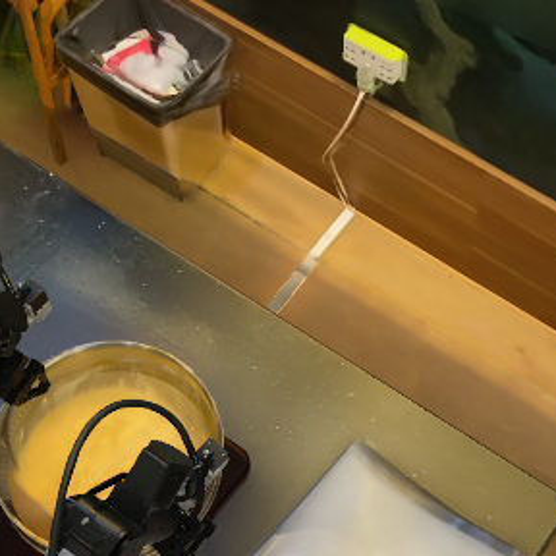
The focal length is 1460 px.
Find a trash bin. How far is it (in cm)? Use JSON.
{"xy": [188, 143], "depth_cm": 328.4}
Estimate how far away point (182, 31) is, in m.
3.266
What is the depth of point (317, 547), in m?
2.041
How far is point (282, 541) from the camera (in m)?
2.052
